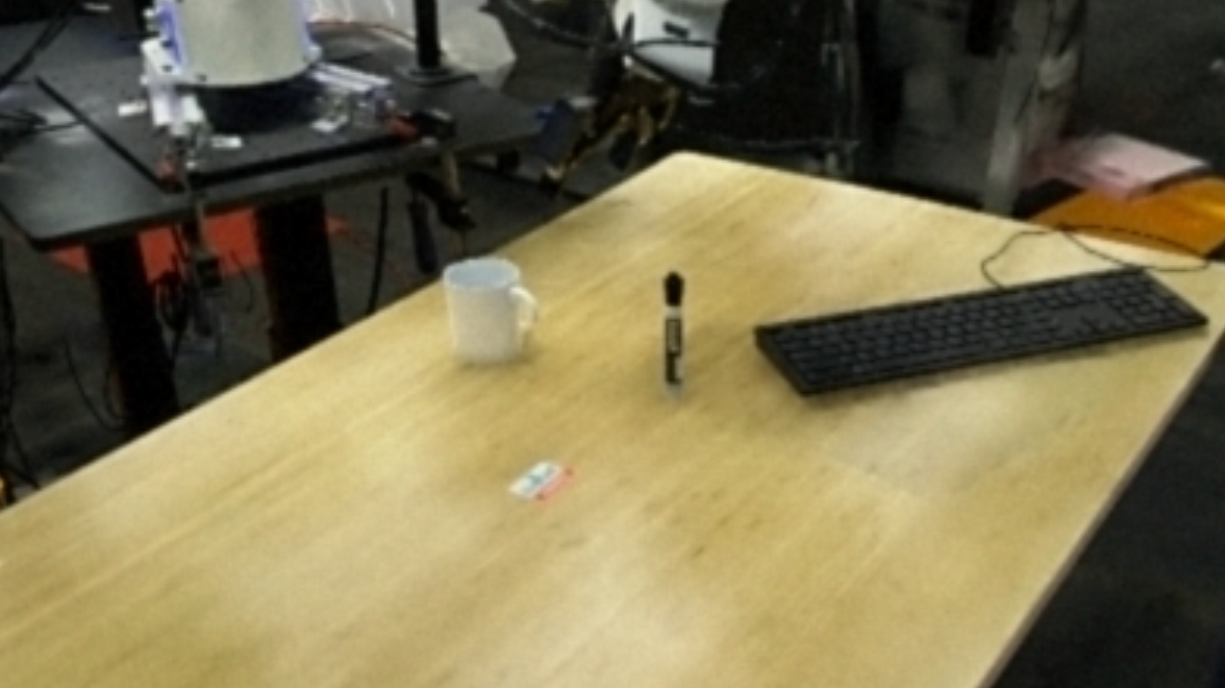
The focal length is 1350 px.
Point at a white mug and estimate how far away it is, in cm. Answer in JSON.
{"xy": [479, 304], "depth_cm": 127.1}
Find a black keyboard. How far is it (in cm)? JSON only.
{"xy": [1039, 329], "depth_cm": 132.1}
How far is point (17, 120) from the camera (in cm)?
150.2
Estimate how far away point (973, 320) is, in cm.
133.5
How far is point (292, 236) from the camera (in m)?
1.521
